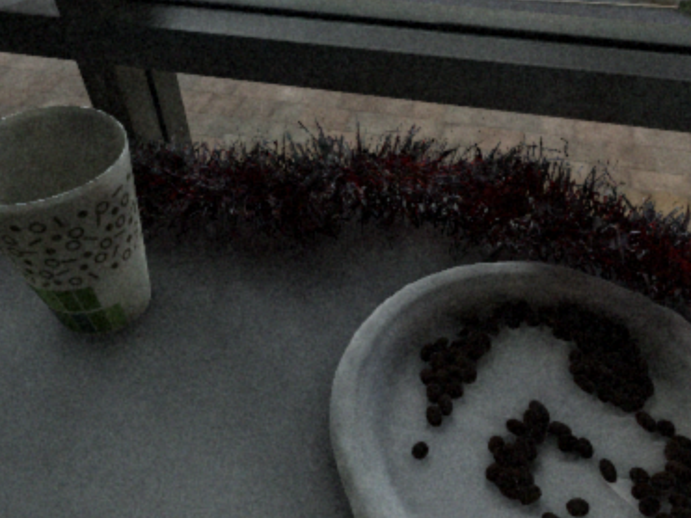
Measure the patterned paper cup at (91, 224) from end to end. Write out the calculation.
True span ≈ 12.7 cm
Endpoints: (1, 119), (150, 293)
Span in the image = √((150 - 1)² + (293 - 119)²) = 229 px
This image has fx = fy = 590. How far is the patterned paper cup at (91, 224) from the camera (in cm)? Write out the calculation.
Distance from the camera = focal length · true span / span in the image = 590 · 12.7 / 229 = 32.7 cm
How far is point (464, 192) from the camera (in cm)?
40.1
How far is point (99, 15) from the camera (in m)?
0.544
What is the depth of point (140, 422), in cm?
31.9
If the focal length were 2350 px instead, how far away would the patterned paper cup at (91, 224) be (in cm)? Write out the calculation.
Distance from the camera = focal length · true span / span in the image = 2350 · 12.7 / 229 = 130.3 cm
